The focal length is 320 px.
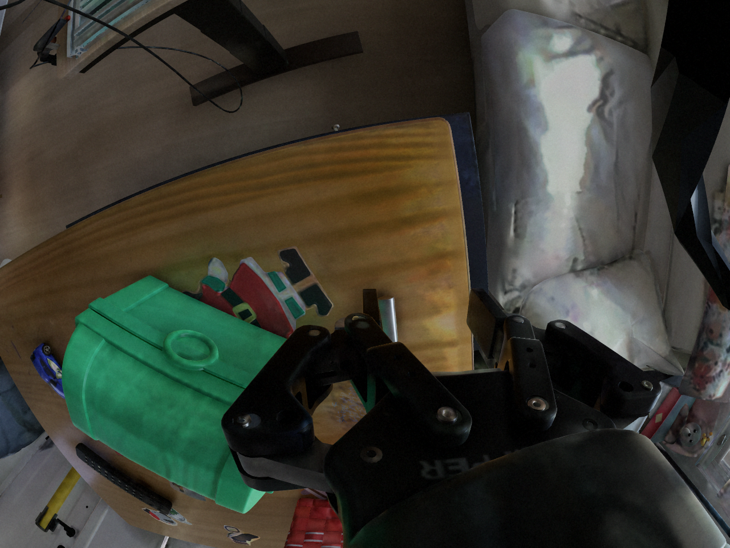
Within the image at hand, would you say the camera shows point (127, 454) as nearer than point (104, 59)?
Yes

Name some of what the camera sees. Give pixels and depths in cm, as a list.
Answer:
- long yellow strip (71, 476): 83.4 cm
- black remote (137, 487): 27.7 cm
- stuffed animal (690, 430): 66.9 cm

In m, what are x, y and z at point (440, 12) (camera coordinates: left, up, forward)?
(-0.268, 0.925, 0.851)

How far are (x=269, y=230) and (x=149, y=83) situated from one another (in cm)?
131.3

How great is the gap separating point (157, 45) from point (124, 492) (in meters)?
1.440

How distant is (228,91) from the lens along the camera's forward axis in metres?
0.899

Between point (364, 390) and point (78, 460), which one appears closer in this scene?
point (364, 390)

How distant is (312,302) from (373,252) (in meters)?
0.049

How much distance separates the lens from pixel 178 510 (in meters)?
0.305

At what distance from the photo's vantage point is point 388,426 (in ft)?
0.246

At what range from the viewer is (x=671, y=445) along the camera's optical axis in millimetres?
810

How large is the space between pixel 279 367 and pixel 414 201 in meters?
0.120

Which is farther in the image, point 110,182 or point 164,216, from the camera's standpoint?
point 110,182

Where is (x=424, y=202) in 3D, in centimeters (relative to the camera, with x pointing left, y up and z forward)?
(-3.3, 4.0, 17.5)

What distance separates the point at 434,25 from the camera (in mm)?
871

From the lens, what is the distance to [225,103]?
0.967m

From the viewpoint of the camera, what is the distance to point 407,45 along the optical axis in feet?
2.958

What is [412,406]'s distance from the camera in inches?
2.95
